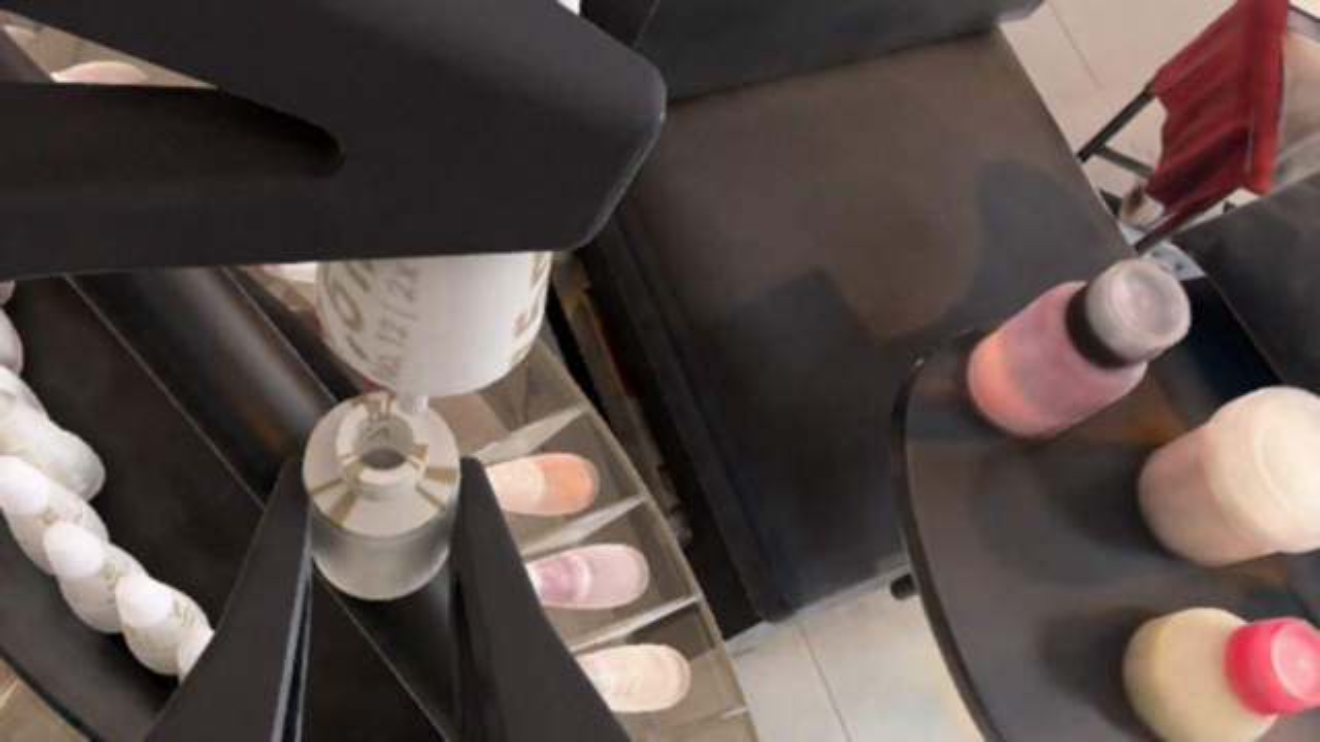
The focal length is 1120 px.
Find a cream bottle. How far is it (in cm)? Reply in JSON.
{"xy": [1205, 707], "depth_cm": 51.7}
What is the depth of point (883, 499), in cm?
78.5
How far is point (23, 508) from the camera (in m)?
0.310
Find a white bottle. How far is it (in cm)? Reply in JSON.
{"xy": [386, 536], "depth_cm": 14.3}
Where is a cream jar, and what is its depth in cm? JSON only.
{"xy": [1174, 516], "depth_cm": 57.6}
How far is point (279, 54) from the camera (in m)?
0.048
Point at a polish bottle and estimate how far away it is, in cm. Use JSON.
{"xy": [562, 479], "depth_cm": 39.8}
